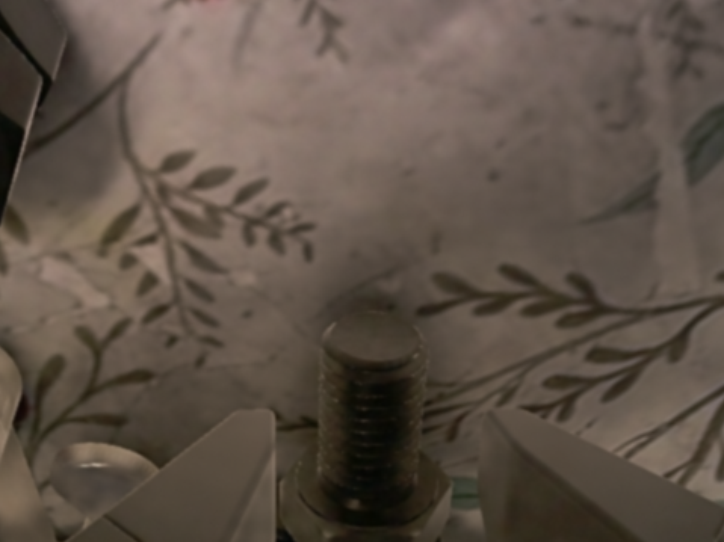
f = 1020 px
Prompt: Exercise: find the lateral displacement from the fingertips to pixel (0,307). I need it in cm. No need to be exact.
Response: 5 centimeters to the left to line up with pixel (0,307).

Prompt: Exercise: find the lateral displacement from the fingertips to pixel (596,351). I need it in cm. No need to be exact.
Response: 3 centimeters to the right to line up with pixel (596,351).

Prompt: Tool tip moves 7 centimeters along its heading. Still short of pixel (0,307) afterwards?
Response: no

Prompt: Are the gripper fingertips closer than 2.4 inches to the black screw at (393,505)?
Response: yes

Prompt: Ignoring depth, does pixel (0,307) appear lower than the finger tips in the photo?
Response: No.

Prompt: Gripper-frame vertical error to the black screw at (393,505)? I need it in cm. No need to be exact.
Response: The TCP, moving up or down in the gripper frame to center on the black screw at (393,505), needs to go 2 centimeters down.

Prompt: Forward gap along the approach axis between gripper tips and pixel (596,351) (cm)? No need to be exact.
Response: I'd say 3 centimeters.

